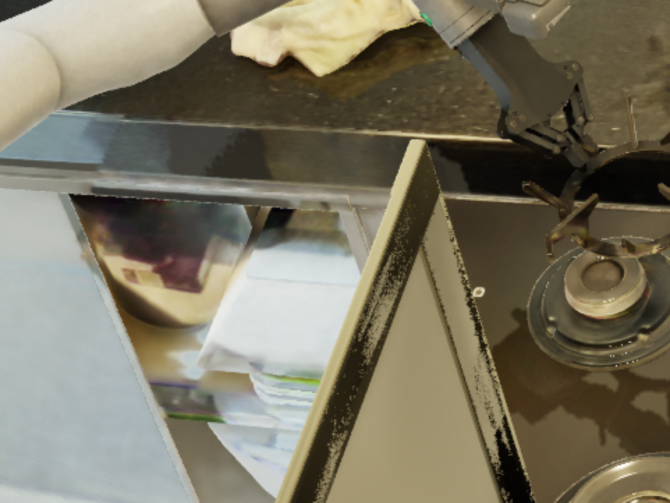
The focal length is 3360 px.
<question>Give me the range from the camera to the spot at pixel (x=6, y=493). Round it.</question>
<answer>376cm</answer>
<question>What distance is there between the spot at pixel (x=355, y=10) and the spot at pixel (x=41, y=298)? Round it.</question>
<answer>57cm</answer>
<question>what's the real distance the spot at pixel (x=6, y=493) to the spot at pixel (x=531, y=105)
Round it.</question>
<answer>115cm</answer>
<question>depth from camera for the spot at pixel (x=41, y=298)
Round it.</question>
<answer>345cm</answer>
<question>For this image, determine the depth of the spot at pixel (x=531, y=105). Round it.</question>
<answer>282cm</answer>
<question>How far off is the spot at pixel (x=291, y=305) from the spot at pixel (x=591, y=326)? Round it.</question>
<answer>62cm</answer>
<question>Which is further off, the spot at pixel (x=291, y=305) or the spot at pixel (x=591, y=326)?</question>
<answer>the spot at pixel (x=291, y=305)</answer>
